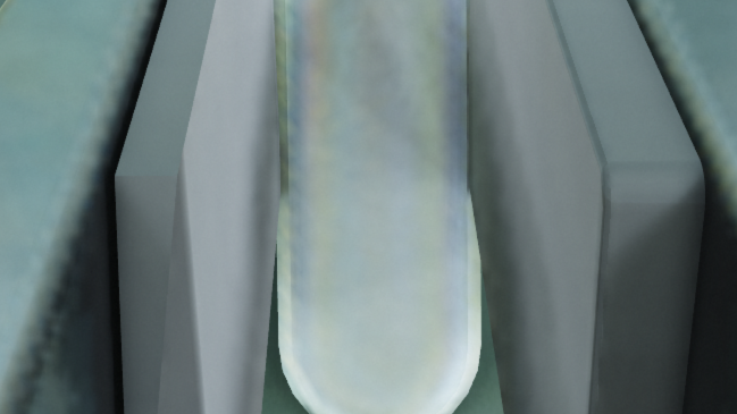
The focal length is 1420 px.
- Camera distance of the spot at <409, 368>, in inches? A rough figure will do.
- It's roughly 4 in from the lens.
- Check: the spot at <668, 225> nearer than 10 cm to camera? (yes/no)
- Yes.
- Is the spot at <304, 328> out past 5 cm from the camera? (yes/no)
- Yes.
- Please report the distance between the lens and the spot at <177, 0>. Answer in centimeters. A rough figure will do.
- I'd estimate 6 cm.
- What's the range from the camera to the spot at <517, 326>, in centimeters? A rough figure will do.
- It's roughly 7 cm from the lens.
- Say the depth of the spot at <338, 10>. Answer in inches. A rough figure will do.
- About 4 in.
